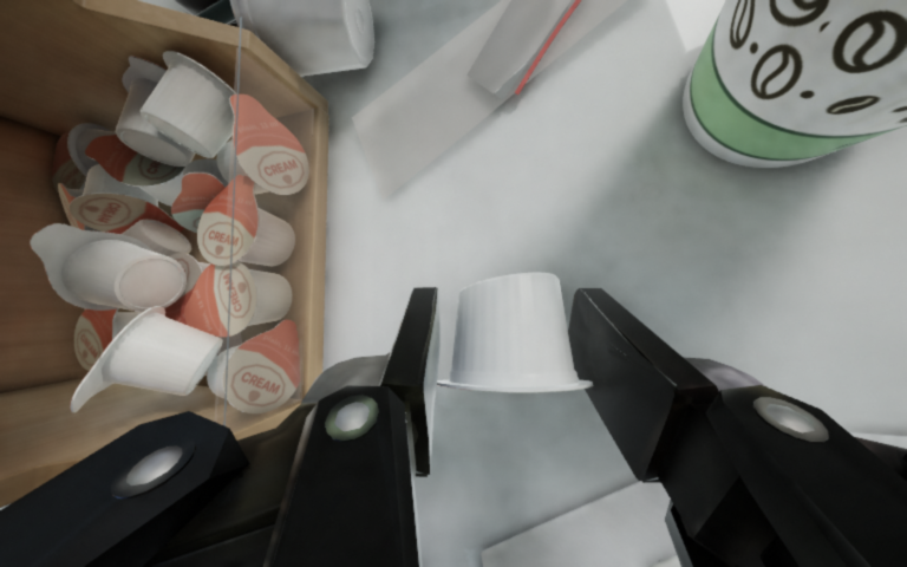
the cream cup at pixel (180,369) left or right of hand: Left
TCP to the small plastic bag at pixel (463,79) along tool axis: 89 mm
distance camera to the cream cup at pixel (180,369): 113 mm
sideways and up-down TCP shift to the small plastic bag: Left 10 mm / up 75 mm
gripper-frame up/down to the cream cup at pixel (180,369): Down 35 mm
